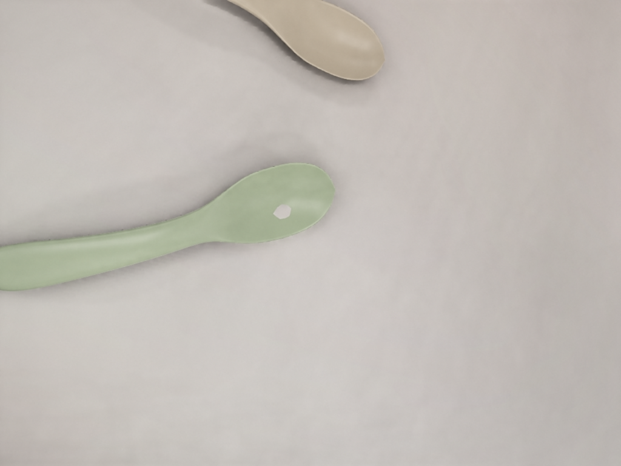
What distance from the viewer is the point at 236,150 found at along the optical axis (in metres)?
0.266

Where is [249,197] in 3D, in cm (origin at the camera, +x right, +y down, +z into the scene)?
(-2.9, -1.7, 26.2)

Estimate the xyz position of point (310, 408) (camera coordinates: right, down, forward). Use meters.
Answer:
(0.000, 0.089, 0.276)

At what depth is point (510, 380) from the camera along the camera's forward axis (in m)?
0.339

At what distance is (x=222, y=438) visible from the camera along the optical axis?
255 mm

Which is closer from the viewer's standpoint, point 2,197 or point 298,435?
point 2,197

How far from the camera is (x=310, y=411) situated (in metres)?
0.276

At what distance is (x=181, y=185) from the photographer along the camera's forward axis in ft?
0.829

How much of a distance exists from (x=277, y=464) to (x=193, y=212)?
13.0cm

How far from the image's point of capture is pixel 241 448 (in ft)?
0.848

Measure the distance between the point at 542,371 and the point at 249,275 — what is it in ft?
0.689

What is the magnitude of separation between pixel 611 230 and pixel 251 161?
275mm

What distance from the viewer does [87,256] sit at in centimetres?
21.9

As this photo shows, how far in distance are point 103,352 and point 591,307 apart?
1.038 ft

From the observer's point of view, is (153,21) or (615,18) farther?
(615,18)

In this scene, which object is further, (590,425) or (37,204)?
(590,425)

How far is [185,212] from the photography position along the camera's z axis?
0.830 feet
